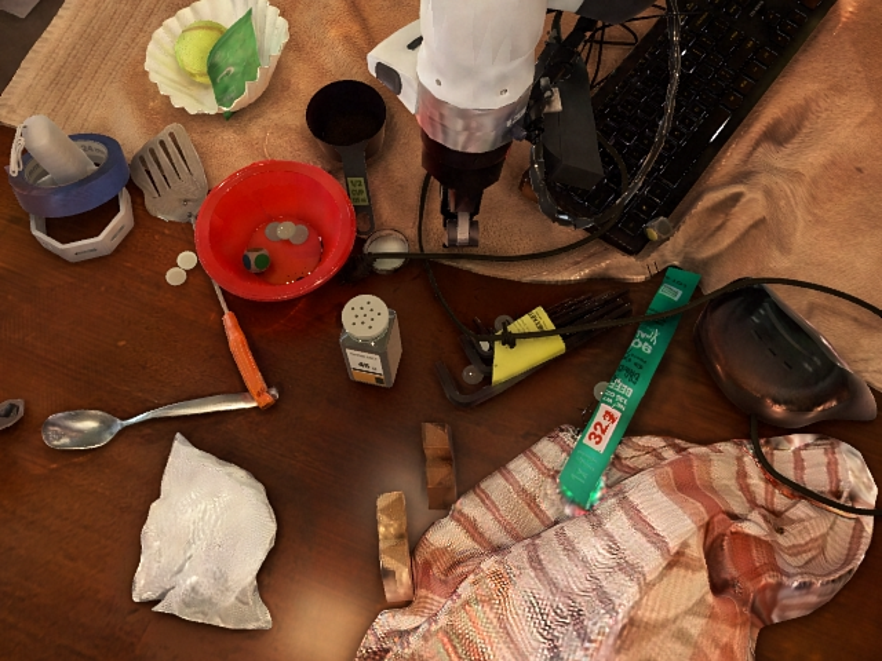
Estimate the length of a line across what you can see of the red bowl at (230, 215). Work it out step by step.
Real size ≈ 14.9 cm
Opposite edges: (202, 266), (347, 194)
Size in the image = √((347 − 202)² + (266 − 194)²) = 162 px
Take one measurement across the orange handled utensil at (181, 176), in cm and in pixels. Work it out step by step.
Real size ≈ 6.7 cm
Opposite edges: (144, 195), (203, 166)
Size in the image = √((203 − 144)² + (195 − 166)²) = 66 px
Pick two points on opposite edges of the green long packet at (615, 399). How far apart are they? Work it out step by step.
Real size ≈ 3.1 cm
Opposite edges: (603, 393), (635, 410)
Size in the image = √((635 − 603)² + (410 − 393)²) = 36 px
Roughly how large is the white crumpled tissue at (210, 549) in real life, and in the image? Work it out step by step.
Real size ≈ 13.4 cm
Opposite edges: (198, 622), (226, 463)
Size in the image = √((226 − 198)² + (622 − 463)²) = 161 px
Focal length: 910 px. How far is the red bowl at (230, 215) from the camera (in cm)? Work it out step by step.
Distance = focal length × real size ÷ size in the image = 910 × 14.9 ÷ 162 = 83.7 cm
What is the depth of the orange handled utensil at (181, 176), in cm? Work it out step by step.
Distance = focal length × real size ÷ size in the image = 910 × 6.7 ÷ 66 = 92.4 cm
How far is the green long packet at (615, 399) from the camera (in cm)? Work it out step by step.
Distance = focal length × real size ÷ size in the image = 910 × 3.1 ÷ 36 = 78.4 cm
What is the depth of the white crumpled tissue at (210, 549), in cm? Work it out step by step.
Distance = focal length × real size ÷ size in the image = 910 × 13.4 ÷ 161 = 75.7 cm
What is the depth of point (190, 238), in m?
0.899
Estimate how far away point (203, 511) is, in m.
0.765
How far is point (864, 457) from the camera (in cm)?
79.7
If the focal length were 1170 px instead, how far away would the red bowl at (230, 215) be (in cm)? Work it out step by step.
Distance = focal length × real size ÷ size in the image = 1170 × 14.9 ÷ 162 = 107.6 cm
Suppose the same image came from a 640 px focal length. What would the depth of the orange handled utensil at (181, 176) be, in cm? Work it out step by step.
Distance = focal length × real size ÷ size in the image = 640 × 6.7 ÷ 66 = 65.0 cm
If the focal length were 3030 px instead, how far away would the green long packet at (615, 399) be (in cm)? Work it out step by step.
Distance = focal length × real size ÷ size in the image = 3030 × 3.1 ÷ 36 = 260.9 cm
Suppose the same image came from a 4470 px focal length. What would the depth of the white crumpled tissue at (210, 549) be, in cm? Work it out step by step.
Distance = focal length × real size ÷ size in the image = 4470 × 13.4 ÷ 161 = 372.0 cm
